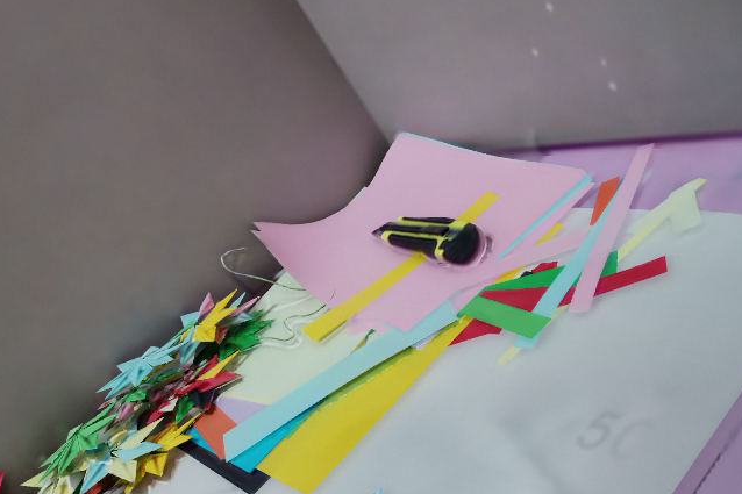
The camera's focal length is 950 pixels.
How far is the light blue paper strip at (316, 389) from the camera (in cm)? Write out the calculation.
True span ≈ 21.2 cm
Edge pixels: (224, 447), (452, 306)
Span in pixels = √((452 - 224)² + (447 - 306)²) = 268 px
Depth = focal length × true span / span in pixels = 950 × 21.2 / 268 = 75.1 cm
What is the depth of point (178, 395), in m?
0.87
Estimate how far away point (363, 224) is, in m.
0.96
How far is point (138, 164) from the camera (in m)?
0.91
